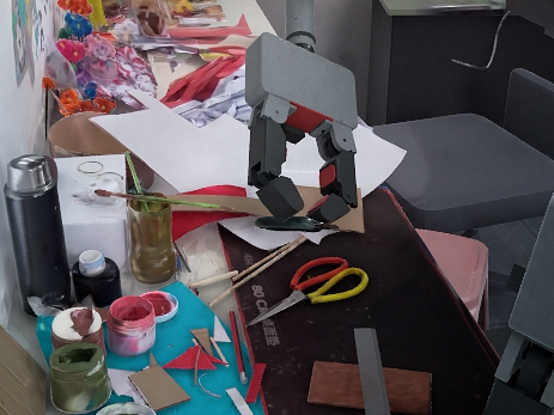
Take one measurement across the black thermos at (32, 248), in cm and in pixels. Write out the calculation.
Real span ~ 6.8 cm
Opposite edges: (13, 251), (65, 243)
Span in pixels = sqrt((65 - 13)**2 + (251 - 243)**2) = 53 px
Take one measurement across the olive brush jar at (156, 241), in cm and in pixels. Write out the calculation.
Real span ~ 5.9 cm
Opposite edges: (130, 242), (172, 241)
Span in pixels = sqrt((172 - 130)**2 + (242 - 241)**2) = 42 px
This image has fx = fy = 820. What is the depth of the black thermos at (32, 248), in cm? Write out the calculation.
Distance = focal length * real span / span in pixels = 820 * 6.8 / 53 = 105.2 cm
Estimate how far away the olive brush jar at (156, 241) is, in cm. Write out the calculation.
Distance = focal length * real span / span in pixels = 820 * 5.9 / 42 = 115.2 cm
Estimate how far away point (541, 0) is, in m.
1.122
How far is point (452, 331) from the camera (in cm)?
105.7
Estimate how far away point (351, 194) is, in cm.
115.6
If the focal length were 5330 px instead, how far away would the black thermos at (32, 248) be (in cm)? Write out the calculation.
Distance = focal length * real span / span in pixels = 5330 * 6.8 / 53 = 683.8 cm
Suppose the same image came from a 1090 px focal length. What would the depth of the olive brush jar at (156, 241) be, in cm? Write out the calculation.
Distance = focal length * real span / span in pixels = 1090 * 5.9 / 42 = 153.1 cm
